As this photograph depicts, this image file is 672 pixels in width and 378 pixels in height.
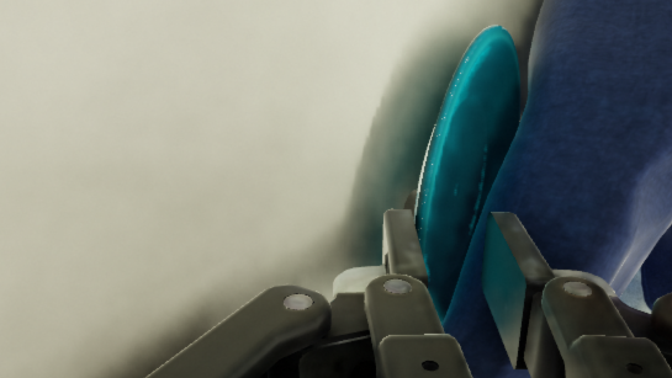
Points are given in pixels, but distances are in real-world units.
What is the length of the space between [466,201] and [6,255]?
157 mm

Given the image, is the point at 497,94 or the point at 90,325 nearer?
the point at 90,325

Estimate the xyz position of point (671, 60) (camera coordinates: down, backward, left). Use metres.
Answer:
(-0.035, -0.185, -0.091)

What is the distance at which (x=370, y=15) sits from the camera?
15.5 cm

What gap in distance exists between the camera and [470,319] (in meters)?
0.176

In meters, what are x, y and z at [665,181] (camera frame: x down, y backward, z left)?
(-0.002, -0.182, -0.088)

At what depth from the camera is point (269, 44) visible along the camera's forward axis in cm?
12.6

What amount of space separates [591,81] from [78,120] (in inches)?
5.80

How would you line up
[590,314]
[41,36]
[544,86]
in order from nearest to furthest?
[41,36] → [590,314] → [544,86]

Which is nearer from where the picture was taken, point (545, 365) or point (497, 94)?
point (545, 365)

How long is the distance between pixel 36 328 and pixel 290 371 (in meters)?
0.043

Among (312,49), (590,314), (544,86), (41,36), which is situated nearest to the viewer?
(41,36)

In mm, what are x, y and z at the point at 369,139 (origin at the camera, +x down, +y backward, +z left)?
(-12, -166, -8)

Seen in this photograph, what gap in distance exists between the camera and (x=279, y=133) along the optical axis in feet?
0.441

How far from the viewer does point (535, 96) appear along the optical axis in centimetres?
20.8

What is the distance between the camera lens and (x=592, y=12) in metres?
0.212

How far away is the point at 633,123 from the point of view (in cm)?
18.0

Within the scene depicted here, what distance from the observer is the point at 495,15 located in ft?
0.729

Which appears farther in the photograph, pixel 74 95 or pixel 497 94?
pixel 497 94

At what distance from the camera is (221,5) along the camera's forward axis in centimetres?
11.3

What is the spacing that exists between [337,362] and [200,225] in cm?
3.4

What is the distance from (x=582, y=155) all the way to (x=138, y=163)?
123 millimetres

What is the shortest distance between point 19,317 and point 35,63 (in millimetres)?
34
